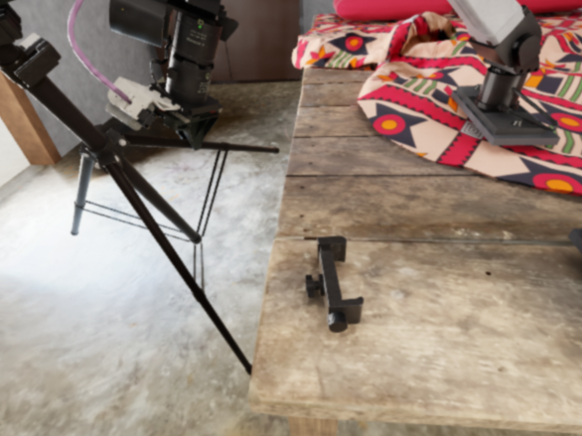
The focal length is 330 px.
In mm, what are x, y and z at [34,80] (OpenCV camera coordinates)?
(-221, -118, 284)

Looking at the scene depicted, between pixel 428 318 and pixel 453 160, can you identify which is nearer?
pixel 428 318

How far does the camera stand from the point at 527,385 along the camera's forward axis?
0.860ft

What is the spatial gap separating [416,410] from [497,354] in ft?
0.310

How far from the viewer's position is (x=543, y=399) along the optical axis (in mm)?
254

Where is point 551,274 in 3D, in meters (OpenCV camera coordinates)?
(0.279, 0.061, 0.349)

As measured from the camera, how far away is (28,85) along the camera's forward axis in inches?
11.15

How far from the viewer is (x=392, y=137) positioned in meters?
0.595

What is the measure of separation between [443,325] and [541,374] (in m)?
0.080

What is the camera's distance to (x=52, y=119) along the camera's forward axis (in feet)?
5.736

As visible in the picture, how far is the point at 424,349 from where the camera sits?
0.289m

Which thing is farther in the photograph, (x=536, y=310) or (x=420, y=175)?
(x=420, y=175)

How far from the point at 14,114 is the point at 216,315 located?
1681 millimetres

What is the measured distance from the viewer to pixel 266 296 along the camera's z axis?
0.340 meters

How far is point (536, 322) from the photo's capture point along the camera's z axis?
306 mm

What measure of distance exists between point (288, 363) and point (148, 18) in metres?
0.415

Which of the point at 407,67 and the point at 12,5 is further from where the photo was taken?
the point at 12,5
